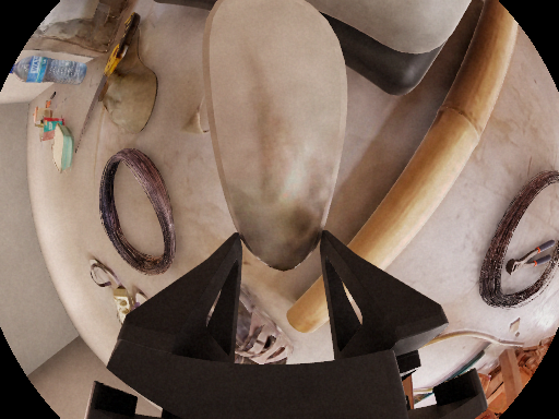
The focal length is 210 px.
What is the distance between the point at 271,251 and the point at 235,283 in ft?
0.087

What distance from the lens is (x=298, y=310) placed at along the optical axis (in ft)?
0.995

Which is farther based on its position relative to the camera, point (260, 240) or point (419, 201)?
point (419, 201)

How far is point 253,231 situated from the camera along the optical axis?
0.342 ft

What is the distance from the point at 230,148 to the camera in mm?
80

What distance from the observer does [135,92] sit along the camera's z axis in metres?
0.303

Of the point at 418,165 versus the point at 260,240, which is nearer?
the point at 260,240

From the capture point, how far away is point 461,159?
17.7cm

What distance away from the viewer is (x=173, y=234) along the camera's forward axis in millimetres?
366

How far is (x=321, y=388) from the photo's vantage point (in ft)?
0.099

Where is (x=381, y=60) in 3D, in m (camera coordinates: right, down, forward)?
(0.092, -0.134, 0.138)

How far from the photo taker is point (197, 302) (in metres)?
0.052

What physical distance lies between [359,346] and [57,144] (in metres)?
0.990

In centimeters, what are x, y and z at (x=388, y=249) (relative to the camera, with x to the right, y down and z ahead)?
(13.4, 4.9, 23.0)

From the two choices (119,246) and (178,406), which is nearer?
(178,406)

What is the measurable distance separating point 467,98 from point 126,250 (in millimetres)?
729

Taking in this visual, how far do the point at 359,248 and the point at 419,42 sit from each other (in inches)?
9.05
